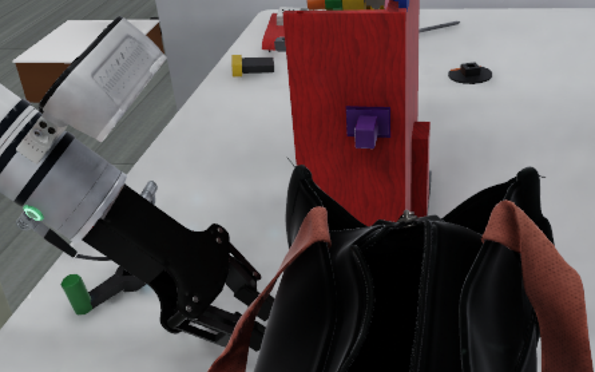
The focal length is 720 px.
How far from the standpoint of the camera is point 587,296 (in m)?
0.565

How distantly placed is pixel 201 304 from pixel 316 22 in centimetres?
21.0

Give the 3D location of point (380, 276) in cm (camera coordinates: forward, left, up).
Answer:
(42.5, -4.9, -5.3)

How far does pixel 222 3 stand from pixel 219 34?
0.196 ft

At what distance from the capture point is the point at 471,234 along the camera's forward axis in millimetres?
352

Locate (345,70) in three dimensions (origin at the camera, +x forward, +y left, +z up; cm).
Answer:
(51.8, -3.5, 8.4)

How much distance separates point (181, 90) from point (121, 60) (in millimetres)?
1002

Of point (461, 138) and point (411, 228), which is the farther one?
point (461, 138)

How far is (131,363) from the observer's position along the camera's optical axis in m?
0.540

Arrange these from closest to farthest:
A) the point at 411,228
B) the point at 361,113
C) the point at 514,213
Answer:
the point at 514,213
the point at 411,228
the point at 361,113

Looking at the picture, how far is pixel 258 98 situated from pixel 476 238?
61.1 cm

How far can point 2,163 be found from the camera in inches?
17.35

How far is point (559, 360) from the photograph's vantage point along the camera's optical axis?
1.015ft

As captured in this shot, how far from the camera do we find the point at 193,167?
78.8 centimetres

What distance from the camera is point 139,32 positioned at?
1.482 ft

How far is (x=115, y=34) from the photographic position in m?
0.434

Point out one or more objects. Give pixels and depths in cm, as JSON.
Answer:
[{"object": "black bag", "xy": [383, 312], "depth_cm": 43.8}, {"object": "black disc", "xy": [463, 72], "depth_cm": 93.3}, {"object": "crank", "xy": [107, 289], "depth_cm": 59.9}]
